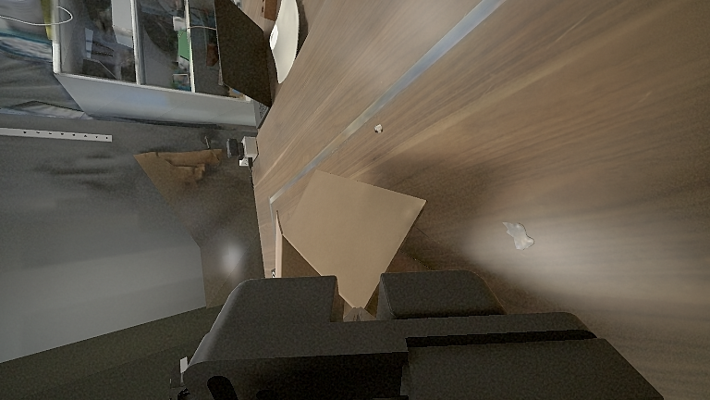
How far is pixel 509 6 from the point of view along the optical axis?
218 mm

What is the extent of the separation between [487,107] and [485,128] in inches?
0.75

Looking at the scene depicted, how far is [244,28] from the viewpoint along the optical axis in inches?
33.76

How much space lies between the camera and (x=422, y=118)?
0.304 m

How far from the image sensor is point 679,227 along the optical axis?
152mm

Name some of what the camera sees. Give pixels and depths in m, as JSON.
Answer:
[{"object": "white plate", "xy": [280, 51], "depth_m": 0.800}, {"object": "white power adapter", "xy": [250, 148], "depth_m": 0.941}, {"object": "black laptop", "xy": [249, 48], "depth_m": 0.864}]

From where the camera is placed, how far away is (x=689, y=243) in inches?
5.87

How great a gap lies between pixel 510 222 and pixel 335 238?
0.566 feet

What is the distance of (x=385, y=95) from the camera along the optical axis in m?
0.355

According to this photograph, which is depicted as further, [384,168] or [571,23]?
[384,168]

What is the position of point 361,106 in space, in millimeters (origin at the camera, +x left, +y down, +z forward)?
(-10, -152, 404)

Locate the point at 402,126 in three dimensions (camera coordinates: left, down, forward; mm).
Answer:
(-64, -99, 332)

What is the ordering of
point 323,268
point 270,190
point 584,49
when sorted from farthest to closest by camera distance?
point 270,190 → point 323,268 → point 584,49

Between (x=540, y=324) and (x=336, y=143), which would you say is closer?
(x=540, y=324)

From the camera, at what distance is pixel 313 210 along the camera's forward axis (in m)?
0.323

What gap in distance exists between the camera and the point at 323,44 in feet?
1.604

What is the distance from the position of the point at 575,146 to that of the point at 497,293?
0.147m

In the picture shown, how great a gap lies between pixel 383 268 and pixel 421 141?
0.176 m
